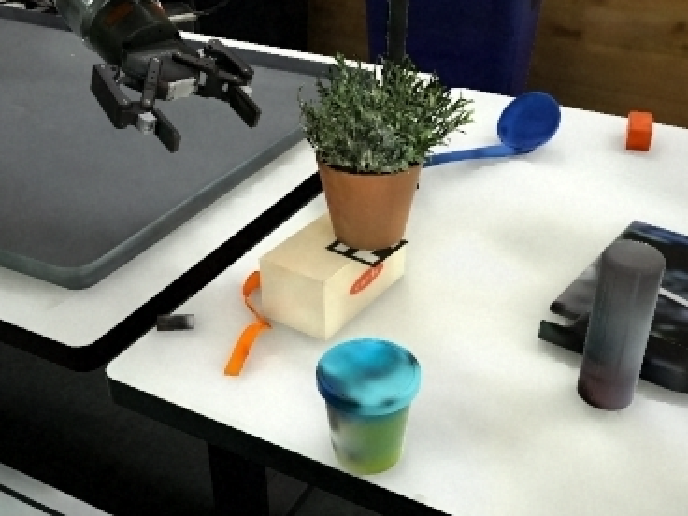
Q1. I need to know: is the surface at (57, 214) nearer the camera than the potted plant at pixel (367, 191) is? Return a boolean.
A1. False

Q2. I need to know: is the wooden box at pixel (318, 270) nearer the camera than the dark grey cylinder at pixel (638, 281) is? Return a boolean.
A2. False

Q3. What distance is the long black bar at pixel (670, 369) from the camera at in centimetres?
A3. 65.5 cm

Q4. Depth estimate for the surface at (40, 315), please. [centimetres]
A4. 74.6 cm

